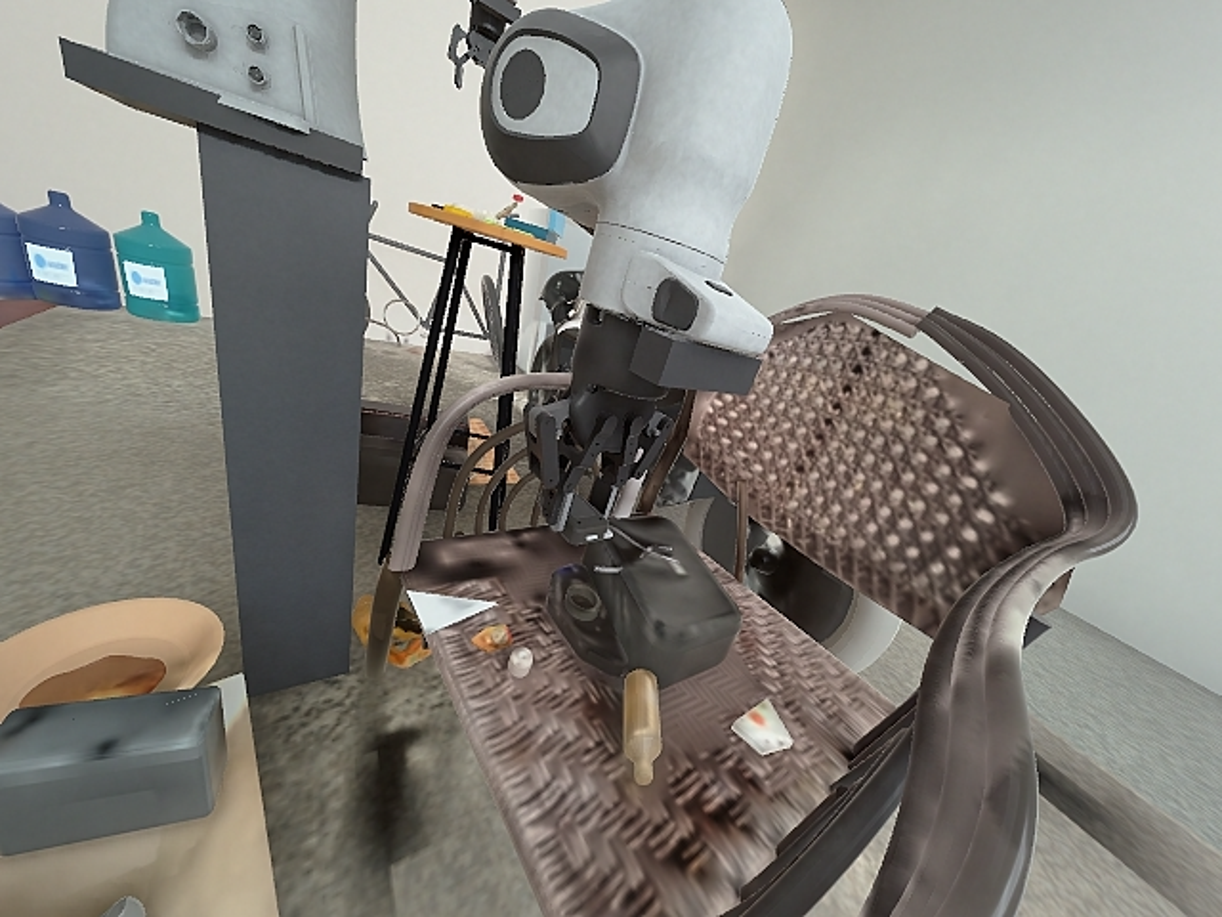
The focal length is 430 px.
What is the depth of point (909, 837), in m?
0.197
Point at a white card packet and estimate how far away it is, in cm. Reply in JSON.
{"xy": [768, 740], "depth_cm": 43.7}
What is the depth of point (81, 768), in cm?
32.6
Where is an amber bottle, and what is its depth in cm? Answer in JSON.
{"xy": [642, 694], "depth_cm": 41.5}
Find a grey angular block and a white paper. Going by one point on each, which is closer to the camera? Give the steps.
Grey angular block: at (163, 742), depth ≈ 34.5 cm
White paper: at (443, 612), depth ≈ 48.1 cm
Comparison: 34.5 < 48.1
Closer to the camera: grey angular block
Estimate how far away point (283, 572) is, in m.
0.615
